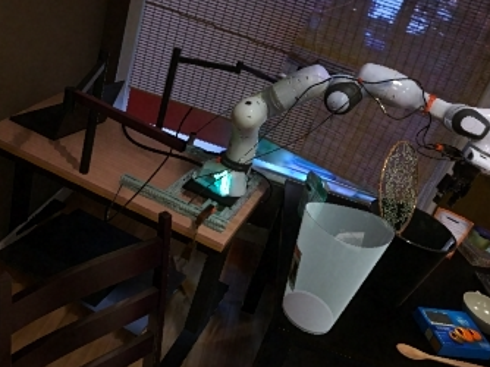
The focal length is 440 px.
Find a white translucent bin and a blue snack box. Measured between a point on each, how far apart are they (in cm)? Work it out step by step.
White translucent bin: at (338, 269), depth ≈ 109.6 cm
Blue snack box: at (451, 325), depth ≈ 134.9 cm
Difference in the image plane ≈ 47.1 cm
Depth difference = 134.9 - 109.6 = 25.3 cm
Straight-line distance = sqrt(difference in the image plane^2 + depth difference^2) = sqrt(47.1^2 + 25.3^2) = 53.5 cm
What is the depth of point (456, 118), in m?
1.355
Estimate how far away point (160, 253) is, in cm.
100.3
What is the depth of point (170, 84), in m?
1.993
